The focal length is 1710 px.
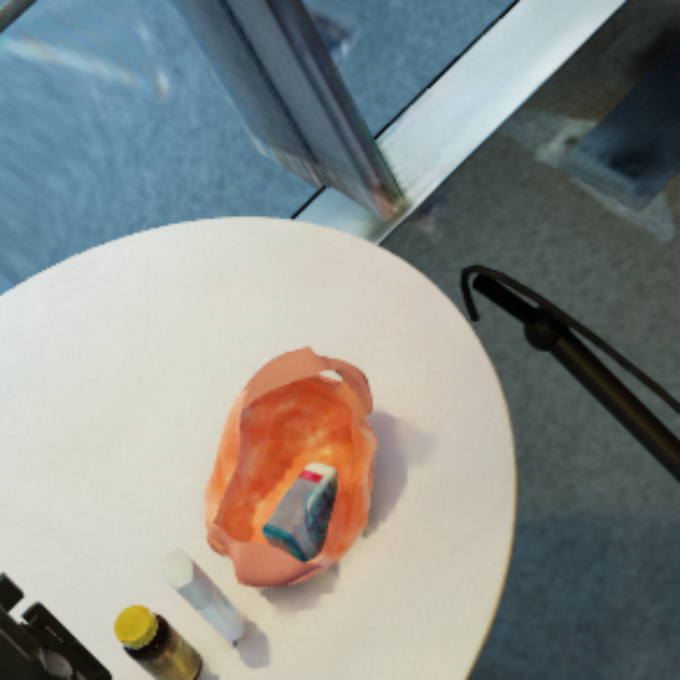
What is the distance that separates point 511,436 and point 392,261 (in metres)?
0.298

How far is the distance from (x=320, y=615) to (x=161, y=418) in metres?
0.352

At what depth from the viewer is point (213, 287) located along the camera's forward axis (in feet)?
6.606

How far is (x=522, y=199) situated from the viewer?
335.1cm

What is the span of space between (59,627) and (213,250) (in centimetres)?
63.0

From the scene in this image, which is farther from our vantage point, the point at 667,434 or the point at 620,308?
the point at 620,308

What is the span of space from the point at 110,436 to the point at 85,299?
0.224 meters

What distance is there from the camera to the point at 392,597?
1.665m

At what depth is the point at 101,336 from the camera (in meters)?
2.038

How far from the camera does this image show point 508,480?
5.553ft

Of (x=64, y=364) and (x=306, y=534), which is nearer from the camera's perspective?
(x=306, y=534)

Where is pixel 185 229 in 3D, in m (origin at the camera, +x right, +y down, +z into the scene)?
(-0.188, -0.134, 2.091)

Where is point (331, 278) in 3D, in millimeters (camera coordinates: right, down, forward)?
(-9, -70, 1948)

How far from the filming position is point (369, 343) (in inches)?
73.60

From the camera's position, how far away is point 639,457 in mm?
2917

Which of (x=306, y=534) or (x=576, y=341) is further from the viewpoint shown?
(x=306, y=534)

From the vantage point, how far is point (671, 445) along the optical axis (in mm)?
1190
